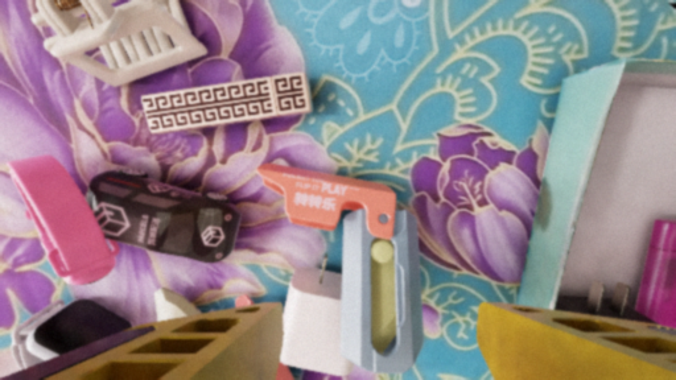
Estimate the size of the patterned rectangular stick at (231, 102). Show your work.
Physical span ≈ 8.0 cm
Endpoints: (145, 116), (310, 91)
Span in pixels = √((310 − 145)² + (116 − 91)²) = 167 px
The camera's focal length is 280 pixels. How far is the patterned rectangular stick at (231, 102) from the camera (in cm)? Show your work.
Depth = focal length × physical span / span in pixels = 280 × 8.0 / 167 = 13.4 cm
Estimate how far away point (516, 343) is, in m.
0.069
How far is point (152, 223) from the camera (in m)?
0.126
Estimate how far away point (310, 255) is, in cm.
16.3
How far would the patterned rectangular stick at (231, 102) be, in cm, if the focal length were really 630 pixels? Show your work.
Depth = focal length × physical span / span in pixels = 630 × 8.0 / 167 = 30.2 cm
